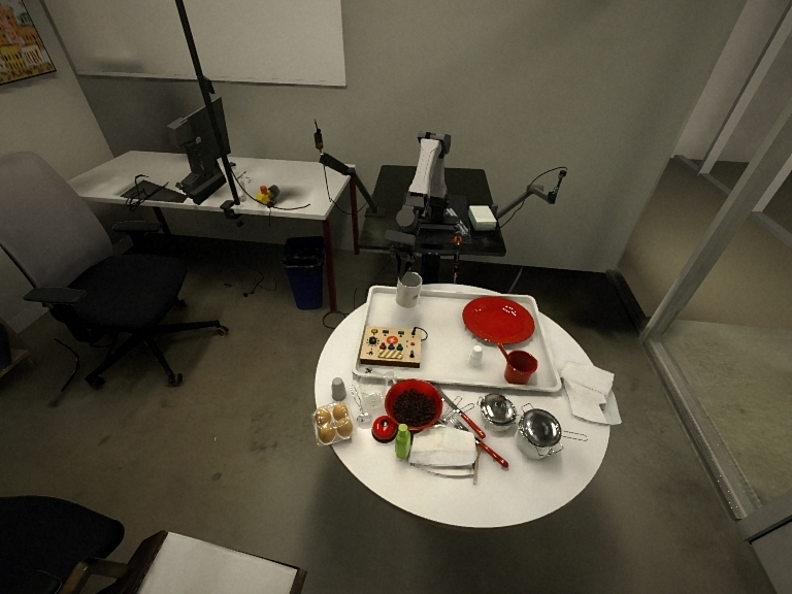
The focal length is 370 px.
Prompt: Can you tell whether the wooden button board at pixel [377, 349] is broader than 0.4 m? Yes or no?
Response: No

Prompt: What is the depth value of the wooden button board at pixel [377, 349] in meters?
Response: 1.2 m

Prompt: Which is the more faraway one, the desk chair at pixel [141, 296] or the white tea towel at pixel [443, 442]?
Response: The desk chair

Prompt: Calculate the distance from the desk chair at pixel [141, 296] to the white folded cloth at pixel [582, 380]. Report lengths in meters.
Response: 2.0 m

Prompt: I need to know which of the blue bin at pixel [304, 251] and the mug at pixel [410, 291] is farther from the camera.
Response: The blue bin

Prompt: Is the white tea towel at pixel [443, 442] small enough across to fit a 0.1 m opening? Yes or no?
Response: No

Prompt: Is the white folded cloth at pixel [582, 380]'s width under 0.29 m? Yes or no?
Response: Yes

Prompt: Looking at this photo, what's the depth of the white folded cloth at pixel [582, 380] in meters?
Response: 1.1 m

